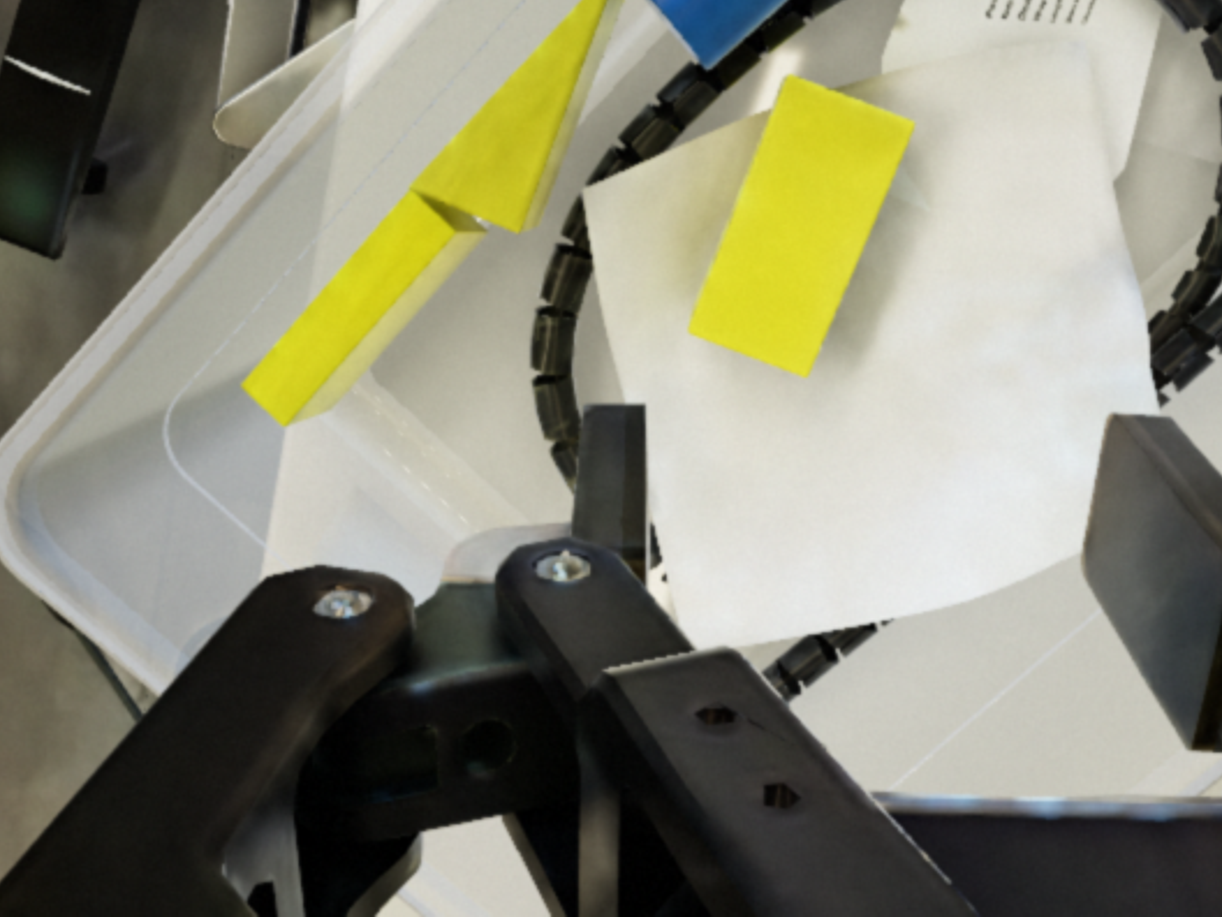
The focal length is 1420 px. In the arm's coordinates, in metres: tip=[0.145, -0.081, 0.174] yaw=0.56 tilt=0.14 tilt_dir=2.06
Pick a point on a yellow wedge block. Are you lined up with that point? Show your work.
Yellow wedge block: at (487, 167)
Going straight down, the gripper lands at: (744, 270)
Offset right in the picture ≈ -0.056 m
Offset up in the picture ≈ 0.021 m
Picture right, in the arm's axes = (cos(yaw), sin(yaw)) = (cos(0.56), sin(0.56)) = (0.847, 0.531)
Picture up, in the arm's axes = (-sin(yaw), cos(yaw)) = (-0.531, 0.847)
Move = offset right × picture right + offset up × picture up = -0.056 × (0.847, 0.531) + 0.021 × (-0.531, 0.847) = (-0.059, -0.012) m
New position = tip + move = (0.145, -0.081) + (-0.059, -0.012) = (0.086, -0.093) m
Length of the move = √((-0.059)² + (-0.012)²) = 0.060 m
Lined up (within 0.02 m)? 0.060 ≥ 0.02, so no
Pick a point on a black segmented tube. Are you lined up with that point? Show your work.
Black segmented tube: at (1188, 10)
Going straight down, the gripper lands at: (744, 270)
Offset right in the picture ≈ 0.098 m
Offset up in the picture ≈ 0.058 m
Picture right, in the arm's axes = (cos(yaw), sin(yaw)) = (cos(0.56), sin(0.56)) = (0.847, 0.531)
Picture up, in the arm's axes = (-sin(yaw), cos(yaw)) = (-0.531, 0.847)
Move = offset right × picture right + offset up × picture up = 0.098 × (0.847, 0.531) + 0.058 × (-0.531, 0.847) = (0.052, 0.101) m
New position = tip + move = (0.145, -0.081) + (0.052, 0.101) = (0.197, 0.020) m
Length of the move = √(0.052² + 0.101²) = 0.114 m
Lined up (within 0.02 m)? 0.114 ≥ 0.02, so no
